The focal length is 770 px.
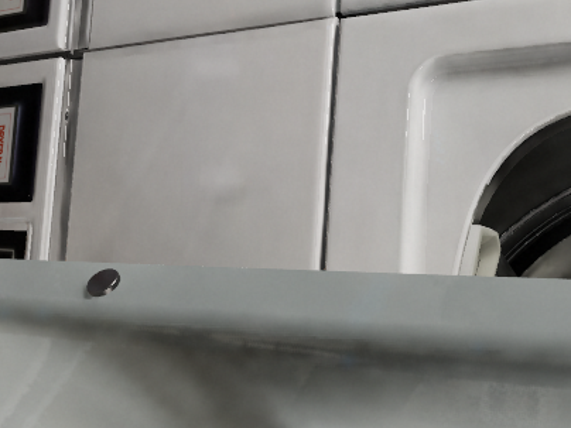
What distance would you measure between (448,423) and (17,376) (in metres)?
0.08

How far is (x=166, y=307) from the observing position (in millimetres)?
115

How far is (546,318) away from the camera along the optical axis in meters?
0.09

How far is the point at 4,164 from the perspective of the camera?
0.77 meters

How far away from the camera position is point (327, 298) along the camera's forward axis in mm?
105

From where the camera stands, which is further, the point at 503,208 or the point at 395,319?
the point at 503,208

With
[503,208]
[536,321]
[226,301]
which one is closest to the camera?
[536,321]

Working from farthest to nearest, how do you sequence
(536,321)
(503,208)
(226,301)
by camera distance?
(503,208)
(226,301)
(536,321)

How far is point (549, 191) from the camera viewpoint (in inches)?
37.83

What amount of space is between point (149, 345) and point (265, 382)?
0.062 ft

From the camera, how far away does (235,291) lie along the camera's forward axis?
112 millimetres

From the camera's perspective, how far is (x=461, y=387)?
0.310ft

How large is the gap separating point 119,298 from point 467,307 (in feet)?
0.18

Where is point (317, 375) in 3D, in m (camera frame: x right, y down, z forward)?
(0.004, 0.022, 0.104)

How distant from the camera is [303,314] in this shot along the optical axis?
0.10m

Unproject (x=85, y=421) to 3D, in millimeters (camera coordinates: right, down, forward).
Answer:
(-38, 39, 143)

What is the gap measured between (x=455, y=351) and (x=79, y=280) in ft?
0.21

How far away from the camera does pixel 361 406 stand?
10.5cm

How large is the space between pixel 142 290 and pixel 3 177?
2.279ft

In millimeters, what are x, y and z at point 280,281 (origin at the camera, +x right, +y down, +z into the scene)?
(-1, 10, 111)

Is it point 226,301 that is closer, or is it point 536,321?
point 536,321
